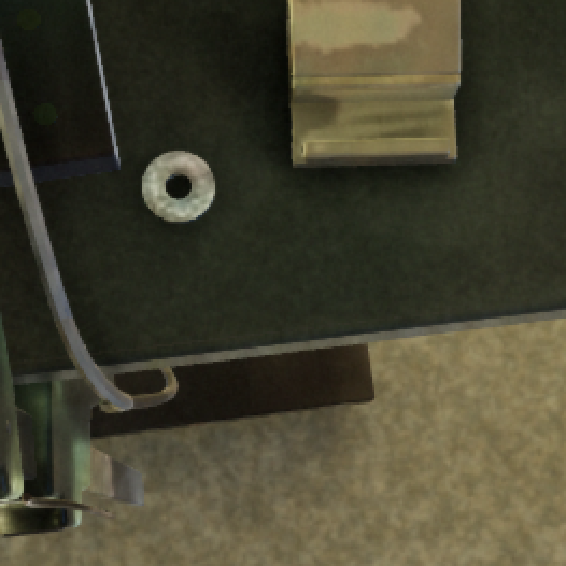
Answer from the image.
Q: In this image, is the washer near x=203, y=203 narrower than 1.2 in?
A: yes
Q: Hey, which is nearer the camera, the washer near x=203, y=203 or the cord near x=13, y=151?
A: the cord
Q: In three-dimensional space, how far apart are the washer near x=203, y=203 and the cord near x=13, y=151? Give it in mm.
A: 54 mm
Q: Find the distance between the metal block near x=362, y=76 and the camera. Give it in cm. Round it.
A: 26 cm
